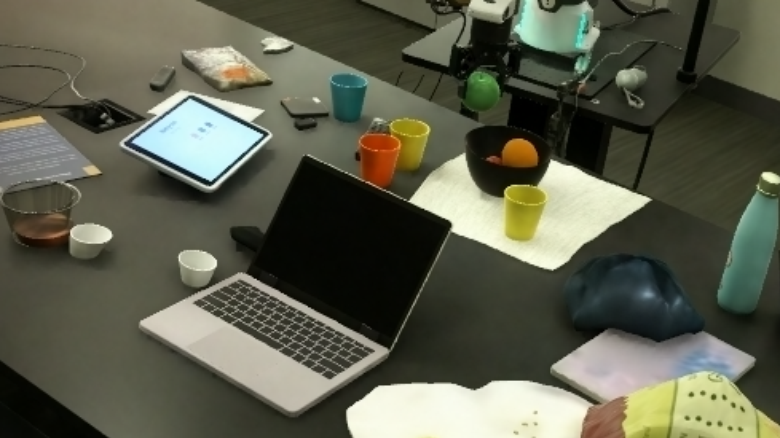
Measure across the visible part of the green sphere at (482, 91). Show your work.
Real size ≈ 7.4 cm
Endpoints: (476, 111), (488, 73)
Size in the image = √((488 - 476)² + (111 - 73)²) = 40 px
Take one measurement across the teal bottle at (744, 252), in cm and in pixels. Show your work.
Real size ≈ 6.8 cm
Endpoints: (730, 248), (770, 259)
Size in the image = √((770 - 730)² + (259 - 248)²) = 41 px
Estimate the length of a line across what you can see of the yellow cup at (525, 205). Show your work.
Real size ≈ 10.6 cm
Endpoints: (525, 184), (525, 241)
Size in the image = 241 - 184 = 57 px
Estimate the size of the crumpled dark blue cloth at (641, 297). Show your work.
Real size ≈ 20.0 cm
Endpoints: (564, 297), (688, 297)
Size in the image = 688 - 564 = 124 px
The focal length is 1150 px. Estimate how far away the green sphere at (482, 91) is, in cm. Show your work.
Depth = focal length × real size / size in the image = 1150 × 7.4 / 40 = 212.8 cm
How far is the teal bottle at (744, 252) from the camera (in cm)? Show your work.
Depth = focal length × real size / size in the image = 1150 × 6.8 / 41 = 190.7 cm
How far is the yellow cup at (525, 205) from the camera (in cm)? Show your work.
Depth = focal length × real size / size in the image = 1150 × 10.6 / 57 = 213.9 cm
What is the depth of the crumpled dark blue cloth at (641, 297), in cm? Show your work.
Depth = focal length × real size / size in the image = 1150 × 20.0 / 124 = 185.5 cm
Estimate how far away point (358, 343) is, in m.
1.727
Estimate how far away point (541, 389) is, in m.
1.709
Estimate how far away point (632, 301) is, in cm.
181.6
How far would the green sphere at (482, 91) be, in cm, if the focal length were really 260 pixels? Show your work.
Depth = focal length × real size / size in the image = 260 × 7.4 / 40 = 48.1 cm
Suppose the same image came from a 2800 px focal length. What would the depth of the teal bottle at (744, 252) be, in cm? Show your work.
Depth = focal length × real size / size in the image = 2800 × 6.8 / 41 = 464.4 cm
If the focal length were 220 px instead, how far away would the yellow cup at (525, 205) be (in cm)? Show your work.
Depth = focal length × real size / size in the image = 220 × 10.6 / 57 = 40.9 cm
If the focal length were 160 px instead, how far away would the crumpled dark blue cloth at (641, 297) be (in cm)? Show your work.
Depth = focal length × real size / size in the image = 160 × 20.0 / 124 = 25.8 cm
